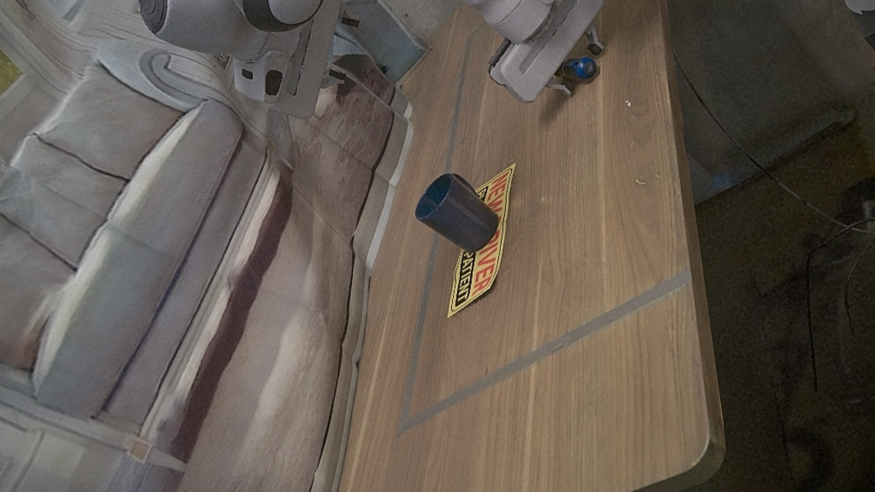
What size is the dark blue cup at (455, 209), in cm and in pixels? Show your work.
Real span ~ 12.6 cm
Endpoints: (426, 189), (494, 235)
Span in pixels = sqrt((494 - 426)**2 + (235 - 189)**2) = 82 px
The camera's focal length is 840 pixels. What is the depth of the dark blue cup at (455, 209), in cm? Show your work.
Depth = focal length * real span / span in pixels = 840 * 12.6 / 82 = 129.1 cm
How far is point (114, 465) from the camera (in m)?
0.976
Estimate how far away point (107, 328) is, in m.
1.107
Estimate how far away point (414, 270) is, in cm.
138.6
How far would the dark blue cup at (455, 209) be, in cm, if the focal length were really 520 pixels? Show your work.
Depth = focal length * real span / span in pixels = 520 * 12.6 / 82 = 79.9 cm
